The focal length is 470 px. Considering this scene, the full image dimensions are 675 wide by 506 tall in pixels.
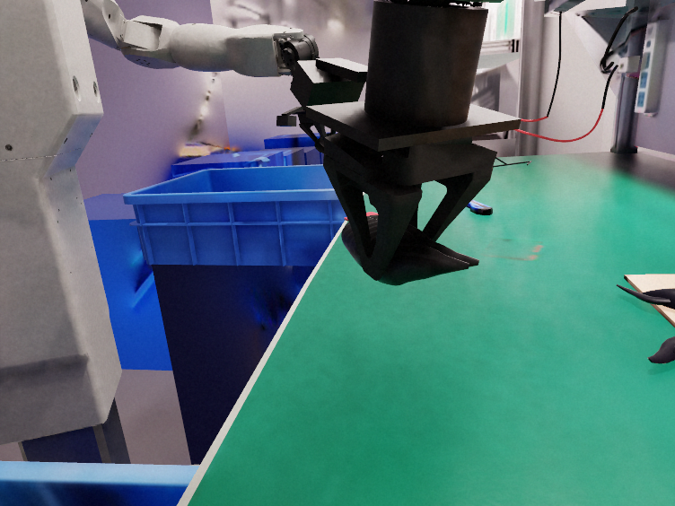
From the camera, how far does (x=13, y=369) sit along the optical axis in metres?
0.674

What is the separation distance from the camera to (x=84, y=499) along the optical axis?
0.326 metres

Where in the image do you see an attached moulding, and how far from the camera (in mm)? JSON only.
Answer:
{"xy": [667, 352], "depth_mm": 298}

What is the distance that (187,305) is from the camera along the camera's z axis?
1.166 m

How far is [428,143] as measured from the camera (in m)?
0.233

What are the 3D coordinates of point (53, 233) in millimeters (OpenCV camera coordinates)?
(-386, -26, 641)

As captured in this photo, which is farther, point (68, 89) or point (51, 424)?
point (51, 424)

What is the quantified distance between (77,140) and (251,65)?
476mm

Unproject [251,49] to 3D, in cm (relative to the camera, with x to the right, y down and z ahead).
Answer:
(-18.7, -44.3, 102.5)

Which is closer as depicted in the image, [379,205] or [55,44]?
[379,205]

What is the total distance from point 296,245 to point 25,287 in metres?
0.521

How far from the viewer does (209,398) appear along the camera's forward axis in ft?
4.083

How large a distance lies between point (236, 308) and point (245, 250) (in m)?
0.157

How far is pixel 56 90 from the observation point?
0.592 meters

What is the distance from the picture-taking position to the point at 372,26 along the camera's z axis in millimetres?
235

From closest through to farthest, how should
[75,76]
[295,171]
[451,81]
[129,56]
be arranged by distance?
1. [451,81]
2. [75,76]
3. [129,56]
4. [295,171]

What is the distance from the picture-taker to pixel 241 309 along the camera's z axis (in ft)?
3.723

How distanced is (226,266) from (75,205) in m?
0.403
